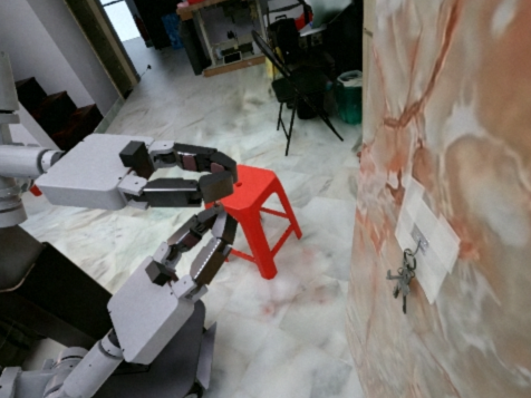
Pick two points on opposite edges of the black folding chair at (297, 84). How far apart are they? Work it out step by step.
Physical span ~ 38.4 cm
Edge pixels: (274, 91), (327, 77)
Span in the image = sqrt((327 - 274)**2 + (91 - 77)**2) = 55 px
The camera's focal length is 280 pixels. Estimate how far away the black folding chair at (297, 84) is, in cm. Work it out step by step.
Depth = focal length * physical span / span in the image = 280 * 38.4 / 55 = 195.5 cm
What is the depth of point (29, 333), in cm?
141.7
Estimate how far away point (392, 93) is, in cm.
32.6
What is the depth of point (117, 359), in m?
0.489
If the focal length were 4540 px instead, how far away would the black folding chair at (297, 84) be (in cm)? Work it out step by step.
Depth = focal length * physical span / span in the image = 4540 * 38.4 / 55 = 3169.7 cm
